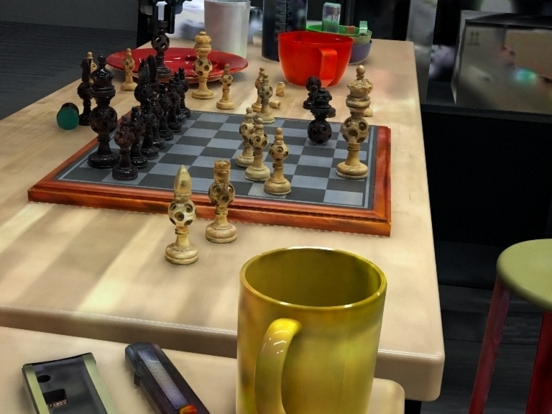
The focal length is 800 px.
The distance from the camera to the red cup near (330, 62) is 1380 millimetres.
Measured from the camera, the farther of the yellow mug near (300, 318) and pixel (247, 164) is pixel (247, 164).
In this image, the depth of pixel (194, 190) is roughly 843 millimetres.
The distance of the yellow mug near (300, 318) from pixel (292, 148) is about 583 millimetres.
